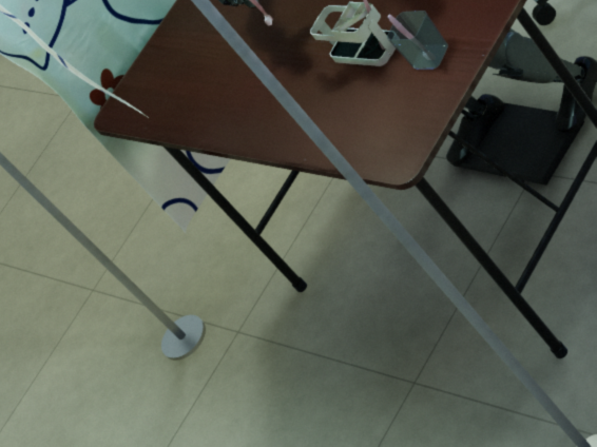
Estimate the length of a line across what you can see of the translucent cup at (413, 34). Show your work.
Physical size ~ 12.8 cm
Edges: (397, 15), (439, 63)
Size in pixels = sqrt((439 - 397)**2 + (63 - 15)**2) = 64 px
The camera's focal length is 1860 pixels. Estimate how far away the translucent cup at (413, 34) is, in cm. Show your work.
Depth = focal length * physical size / size in pixels = 1860 * 12.8 / 64 = 372.0 cm
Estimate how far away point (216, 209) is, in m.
5.064
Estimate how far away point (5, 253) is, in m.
5.502
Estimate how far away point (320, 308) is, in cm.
457.6
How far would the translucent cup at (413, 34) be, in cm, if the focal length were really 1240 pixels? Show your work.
Depth = focal length * physical size / size in pixels = 1240 * 12.8 / 64 = 248.0 cm
